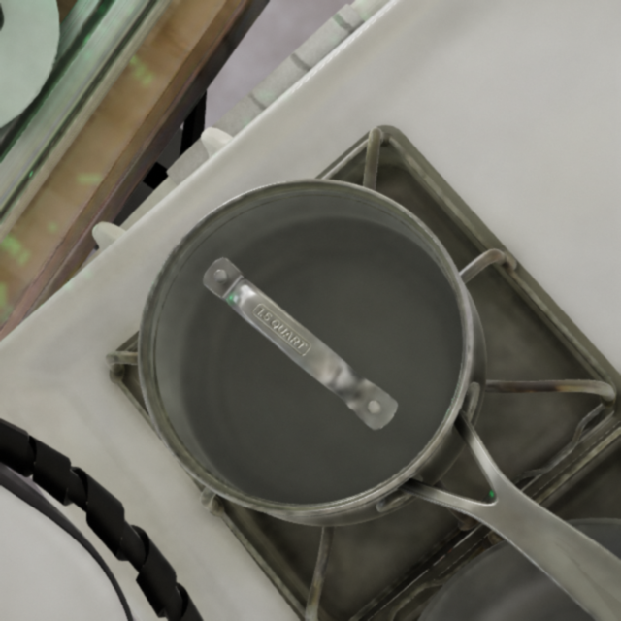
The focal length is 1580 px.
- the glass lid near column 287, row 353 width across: 16.9 centimetres
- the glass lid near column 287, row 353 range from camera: 74.1 centimetres
